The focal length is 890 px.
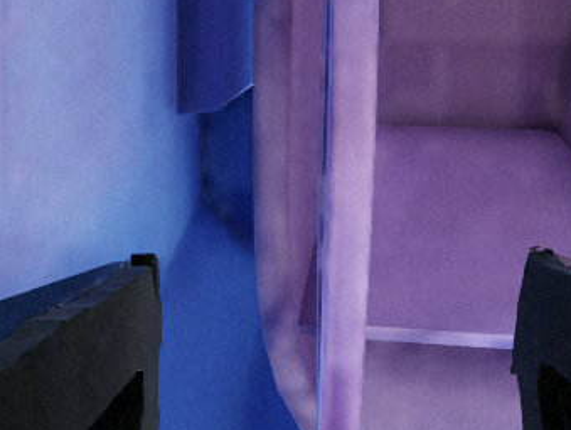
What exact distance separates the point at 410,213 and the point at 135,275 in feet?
0.689

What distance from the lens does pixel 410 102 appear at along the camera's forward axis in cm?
35.1

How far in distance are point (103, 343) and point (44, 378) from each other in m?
0.015

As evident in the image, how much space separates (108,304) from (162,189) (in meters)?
0.246

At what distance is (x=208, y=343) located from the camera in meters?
0.330

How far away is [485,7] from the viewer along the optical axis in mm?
333

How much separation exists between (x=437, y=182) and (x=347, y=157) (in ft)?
0.607

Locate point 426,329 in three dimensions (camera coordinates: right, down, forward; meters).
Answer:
(0.037, 0.030, 0.230)

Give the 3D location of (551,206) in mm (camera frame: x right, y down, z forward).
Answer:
(90, -3, 298)

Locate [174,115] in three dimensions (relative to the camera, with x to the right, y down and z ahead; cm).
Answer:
(-4.0, -3.6, 32.3)

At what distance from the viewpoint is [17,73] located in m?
0.176

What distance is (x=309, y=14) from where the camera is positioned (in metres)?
0.228

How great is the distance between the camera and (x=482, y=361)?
0.287 m

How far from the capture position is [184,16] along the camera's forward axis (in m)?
0.314

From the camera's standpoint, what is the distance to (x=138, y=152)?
0.917ft

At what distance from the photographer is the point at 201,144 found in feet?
1.227

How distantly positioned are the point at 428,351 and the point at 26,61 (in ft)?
0.543
